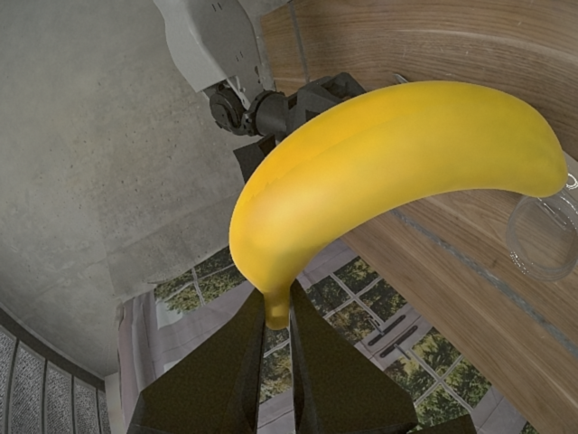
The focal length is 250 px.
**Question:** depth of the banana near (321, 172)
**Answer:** Around 2.2 inches.

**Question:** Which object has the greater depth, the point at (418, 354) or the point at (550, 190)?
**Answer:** The farther one is the point at (418, 354).

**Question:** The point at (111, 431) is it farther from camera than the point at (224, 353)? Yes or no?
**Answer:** yes

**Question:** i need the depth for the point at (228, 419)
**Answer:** It's about 1.5 inches away.

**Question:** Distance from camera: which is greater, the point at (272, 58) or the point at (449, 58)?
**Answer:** The point at (272, 58) is the farther one.

